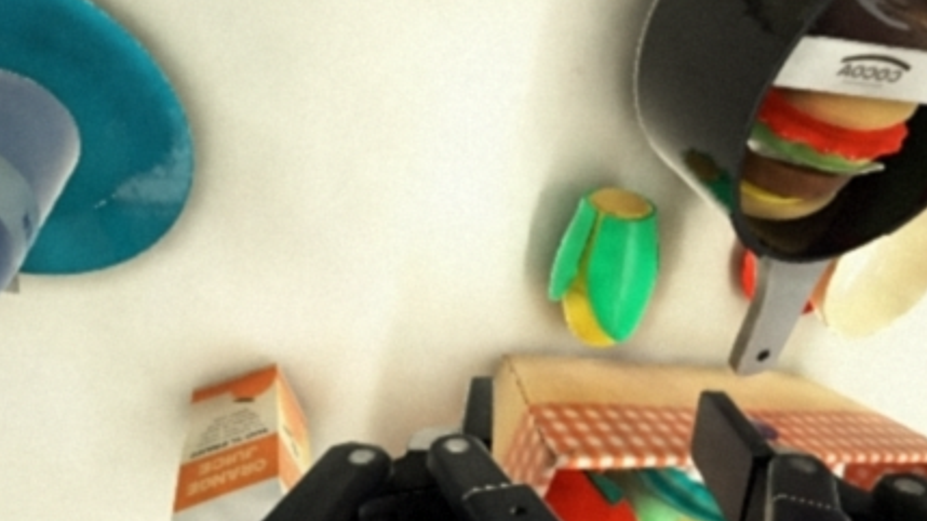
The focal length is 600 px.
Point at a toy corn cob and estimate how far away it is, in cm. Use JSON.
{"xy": [625, 269], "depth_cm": 25.2}
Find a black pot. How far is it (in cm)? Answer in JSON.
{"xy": [683, 83], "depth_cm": 20.3}
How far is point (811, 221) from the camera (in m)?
0.247
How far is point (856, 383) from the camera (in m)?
0.436
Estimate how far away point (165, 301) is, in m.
0.243
